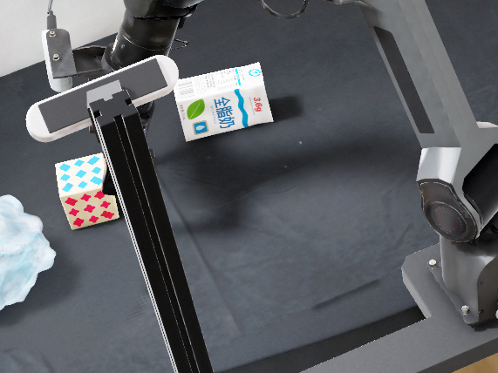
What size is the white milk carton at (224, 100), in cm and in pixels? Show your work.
Real size ≈ 10.3 cm
Edges: (178, 111), (264, 91)
Size in pixels = √((264 - 178)² + (111 - 91)²) = 88 px
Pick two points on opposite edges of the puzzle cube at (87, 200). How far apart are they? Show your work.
Real size ≈ 7.7 cm
Edges: (77, 158), (94, 224)
Size in pixels = √((94 - 77)² + (224 - 158)²) = 68 px
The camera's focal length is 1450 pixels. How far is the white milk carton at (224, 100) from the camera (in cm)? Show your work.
Distance from the camera = focal length × real size / size in pixels = 1450 × 10.3 / 88 = 169.7 cm
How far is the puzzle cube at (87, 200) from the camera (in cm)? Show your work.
Distance from the camera = focal length × real size / size in pixels = 1450 × 7.7 / 68 = 164.2 cm
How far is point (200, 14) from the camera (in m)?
1.893
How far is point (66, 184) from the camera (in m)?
1.628
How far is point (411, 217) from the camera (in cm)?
158.5
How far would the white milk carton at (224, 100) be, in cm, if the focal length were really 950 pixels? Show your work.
Distance from the camera = focal length × real size / size in pixels = 950 × 10.3 / 88 = 111.2 cm
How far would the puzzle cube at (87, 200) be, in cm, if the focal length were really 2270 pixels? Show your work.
Distance from the camera = focal length × real size / size in pixels = 2270 × 7.7 / 68 = 257.0 cm
